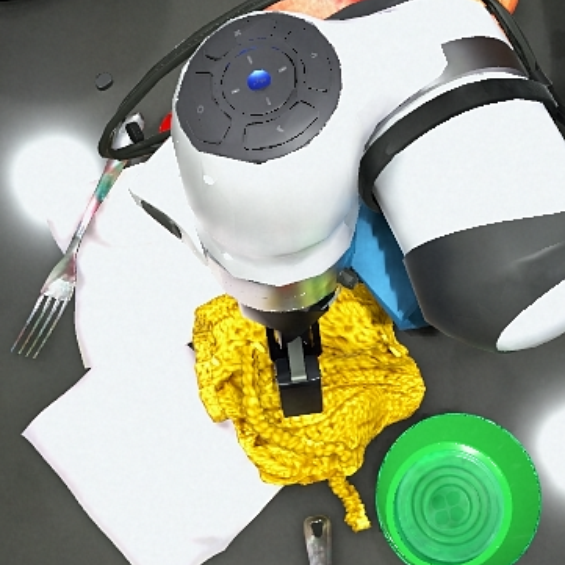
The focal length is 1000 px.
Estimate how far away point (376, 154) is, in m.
0.461
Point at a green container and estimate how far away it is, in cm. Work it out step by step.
Pixel: (451, 515)
Edges: (375, 498), (541, 498)
Apparent size = 541 - 375 = 166 px
Physical size ~ 12.0 cm
Depth = focal length * physical size / apparent size = 1000 * 12.0 / 166 = 72.3 cm
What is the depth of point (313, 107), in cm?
41.3
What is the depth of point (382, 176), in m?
0.471
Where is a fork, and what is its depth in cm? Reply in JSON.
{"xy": [61, 282], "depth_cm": 78.7}
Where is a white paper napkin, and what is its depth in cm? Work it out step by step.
Pixel: (185, 506)
Edges: (89, 369), (229, 541)
Apparent size = sqrt((229 - 89)**2 + (541 - 369)**2) = 222 px
Physical size ~ 17.0 cm
Depth = focal length * physical size / apparent size = 1000 * 17.0 / 222 = 76.6 cm
